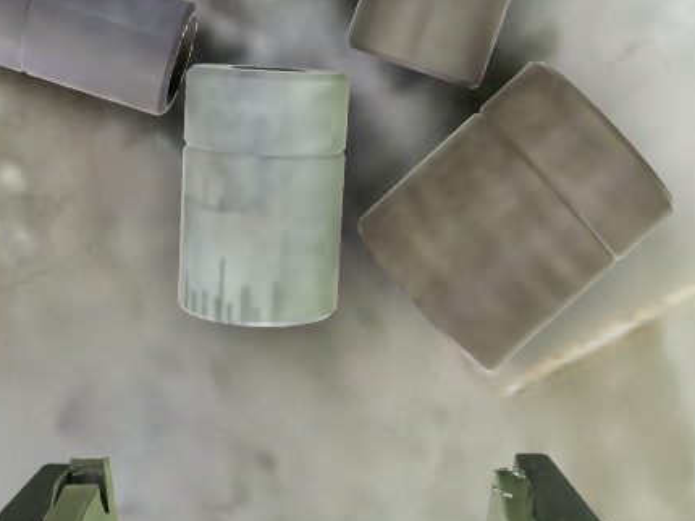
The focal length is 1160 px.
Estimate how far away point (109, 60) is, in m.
0.175
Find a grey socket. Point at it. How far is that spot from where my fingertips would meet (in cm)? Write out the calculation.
Where the fingertips would meet: at (299, 516), depth ≈ 9.6 cm
Grey socket: at (251, 269), depth ≈ 17.3 cm
Ahead = object depth − fingertip depth = 17.3 − 9.6 = 7.7 cm
Right of the fingertips ≈ -1.0 cm
Down from the fingertips ≈ -1.6 cm
Straight-line distance = √(ahead² + right² + down²) = √(7.7² + (-1.0)² + (-1.6)²) = 7.9 cm
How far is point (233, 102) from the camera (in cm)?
17.0
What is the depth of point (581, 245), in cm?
16.7
